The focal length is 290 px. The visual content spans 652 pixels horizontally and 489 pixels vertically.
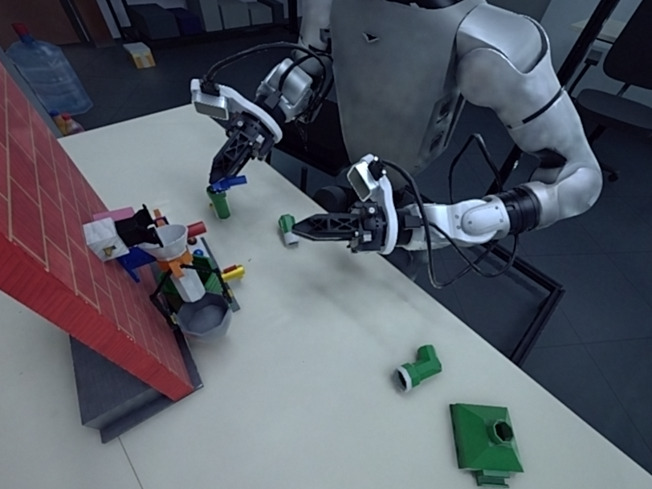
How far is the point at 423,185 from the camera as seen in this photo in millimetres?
1868

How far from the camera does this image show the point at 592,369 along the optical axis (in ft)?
3.65

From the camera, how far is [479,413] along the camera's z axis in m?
0.31

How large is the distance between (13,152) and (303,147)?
1.10 meters

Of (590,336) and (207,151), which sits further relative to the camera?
(590,336)

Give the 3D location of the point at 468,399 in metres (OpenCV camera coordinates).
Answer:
(0.182, 0.195, 0.346)

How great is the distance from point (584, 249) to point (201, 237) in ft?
6.60

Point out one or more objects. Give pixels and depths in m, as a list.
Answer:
- hopper [490,468]: 0.285 m
- pail [215,316]: 0.356 m
- pipe bend [408,372]: 0.336 m

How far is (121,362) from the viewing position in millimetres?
244

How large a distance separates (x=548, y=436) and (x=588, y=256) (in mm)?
1731

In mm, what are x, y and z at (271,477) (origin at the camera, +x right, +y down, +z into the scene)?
(-53, 239, 299)

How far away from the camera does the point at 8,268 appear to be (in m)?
0.15

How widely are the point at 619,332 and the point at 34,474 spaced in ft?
6.25

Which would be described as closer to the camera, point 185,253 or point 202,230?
point 185,253

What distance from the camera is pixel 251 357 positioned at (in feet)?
1.24

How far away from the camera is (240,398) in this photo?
1.138ft

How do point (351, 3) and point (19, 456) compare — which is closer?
point (19, 456)

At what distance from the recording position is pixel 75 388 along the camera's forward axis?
354 millimetres
